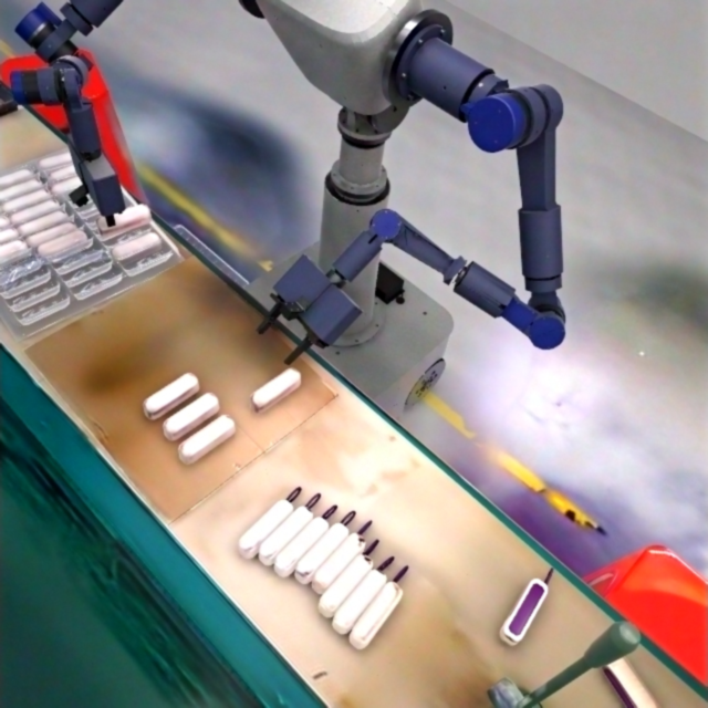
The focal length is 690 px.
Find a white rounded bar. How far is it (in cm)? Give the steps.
Pixel: (144, 216)
Edge pixels: (97, 229), (150, 212)
Size in the image = sqrt((150 - 97)^2 + (229 - 212)^2) = 56 px
Actual size: about 10.8 cm
Depth = focal length * actual size / size in the image = 690 * 10.8 / 56 = 133.1 cm
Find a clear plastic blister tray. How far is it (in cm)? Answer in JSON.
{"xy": [38, 310], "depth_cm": 134.5}
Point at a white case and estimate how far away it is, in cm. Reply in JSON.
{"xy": [314, 530], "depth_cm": 109.5}
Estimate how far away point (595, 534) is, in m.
2.059
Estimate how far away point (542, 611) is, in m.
1.088
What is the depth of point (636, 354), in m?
2.497
